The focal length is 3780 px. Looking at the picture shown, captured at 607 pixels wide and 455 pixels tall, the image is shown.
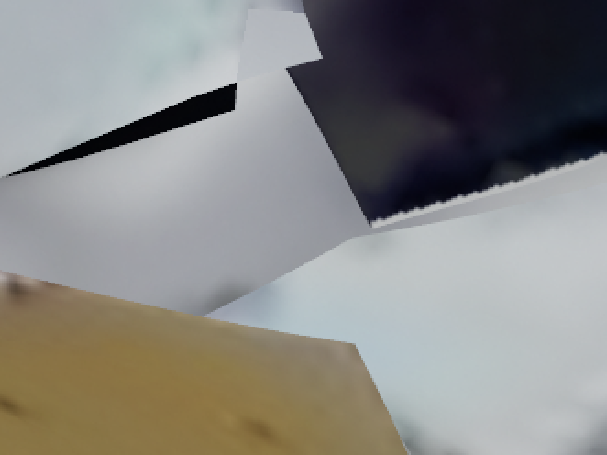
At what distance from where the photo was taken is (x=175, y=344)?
0.55 meters

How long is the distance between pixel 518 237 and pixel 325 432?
0.203 ft

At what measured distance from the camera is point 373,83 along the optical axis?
0.60m

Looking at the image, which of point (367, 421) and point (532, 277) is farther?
point (532, 277)

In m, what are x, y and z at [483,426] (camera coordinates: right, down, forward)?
(0.027, 0.030, 0.569)

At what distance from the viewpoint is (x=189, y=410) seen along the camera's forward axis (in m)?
0.54

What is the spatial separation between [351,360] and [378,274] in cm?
3.3

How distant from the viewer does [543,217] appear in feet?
1.95

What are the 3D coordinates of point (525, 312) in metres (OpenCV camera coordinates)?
(0.034, 0.013, 0.585)

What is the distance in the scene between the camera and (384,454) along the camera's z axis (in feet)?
1.79

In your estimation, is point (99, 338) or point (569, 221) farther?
point (569, 221)

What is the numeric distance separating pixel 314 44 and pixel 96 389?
72mm

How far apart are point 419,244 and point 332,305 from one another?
17 mm

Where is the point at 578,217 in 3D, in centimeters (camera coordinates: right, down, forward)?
(4.3, -0.2, 59.4)

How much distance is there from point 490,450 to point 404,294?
32 mm

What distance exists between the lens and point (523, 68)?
1.971 feet

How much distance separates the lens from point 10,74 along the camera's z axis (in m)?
0.55

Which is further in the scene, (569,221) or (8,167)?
(569,221)

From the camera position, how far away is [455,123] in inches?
23.45

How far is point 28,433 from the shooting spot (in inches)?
20.07

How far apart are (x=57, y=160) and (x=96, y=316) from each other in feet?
0.15
